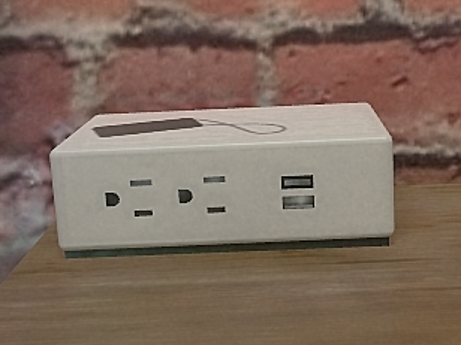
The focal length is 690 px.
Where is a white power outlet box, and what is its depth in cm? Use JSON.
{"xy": [159, 156], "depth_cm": 28.0}
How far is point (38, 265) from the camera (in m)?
0.28
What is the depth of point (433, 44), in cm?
36.6
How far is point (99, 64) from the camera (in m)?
0.37
